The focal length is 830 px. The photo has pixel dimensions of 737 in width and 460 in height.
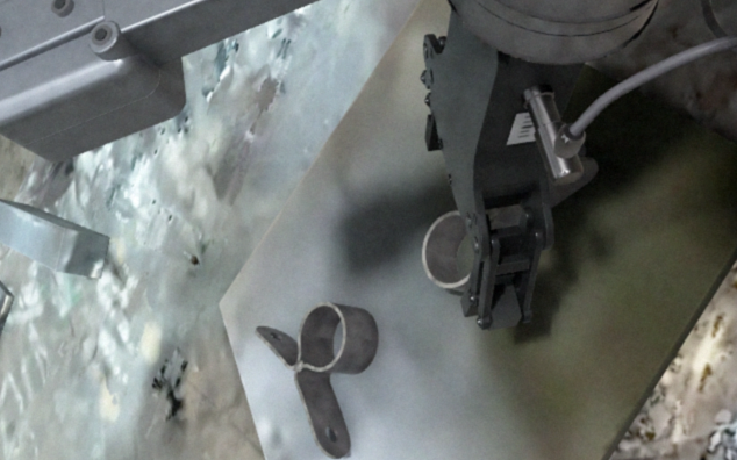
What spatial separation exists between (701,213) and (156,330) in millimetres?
408

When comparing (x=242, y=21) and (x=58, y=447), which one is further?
(x=58, y=447)

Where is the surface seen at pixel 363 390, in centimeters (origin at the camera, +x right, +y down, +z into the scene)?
(-0.3, 8.6, 44.5)

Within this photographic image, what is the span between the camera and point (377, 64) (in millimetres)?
500

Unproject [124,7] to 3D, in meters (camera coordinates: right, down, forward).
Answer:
(-0.054, -0.050, 0.185)

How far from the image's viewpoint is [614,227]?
1.183 feet

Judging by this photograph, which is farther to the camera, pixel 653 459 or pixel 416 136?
pixel 416 136

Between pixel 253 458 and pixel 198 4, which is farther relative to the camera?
pixel 253 458

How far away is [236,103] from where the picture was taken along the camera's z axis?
595mm

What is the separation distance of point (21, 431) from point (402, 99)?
18.86 inches

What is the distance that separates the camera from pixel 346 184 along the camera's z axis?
48.5 centimetres

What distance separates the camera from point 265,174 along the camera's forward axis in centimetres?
55.5

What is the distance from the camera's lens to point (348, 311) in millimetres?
438

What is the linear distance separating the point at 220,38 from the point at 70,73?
0.113 ft

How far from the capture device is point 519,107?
236 millimetres

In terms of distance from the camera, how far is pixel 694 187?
339 millimetres

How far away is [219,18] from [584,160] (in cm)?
21.3
